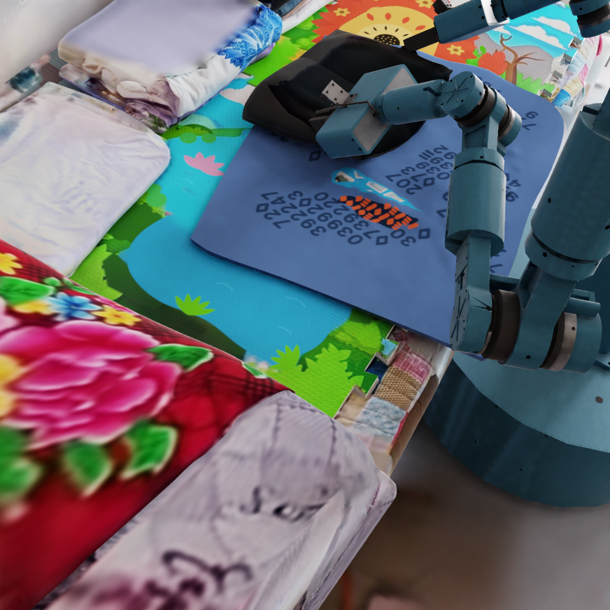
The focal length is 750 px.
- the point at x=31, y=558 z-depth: 56 centimeters
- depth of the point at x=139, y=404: 75 centimeters
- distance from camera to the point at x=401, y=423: 98 centimeters
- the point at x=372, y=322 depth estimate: 105 centimeters
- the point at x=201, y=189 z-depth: 119 centimeters
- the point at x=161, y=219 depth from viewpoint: 114 centimeters
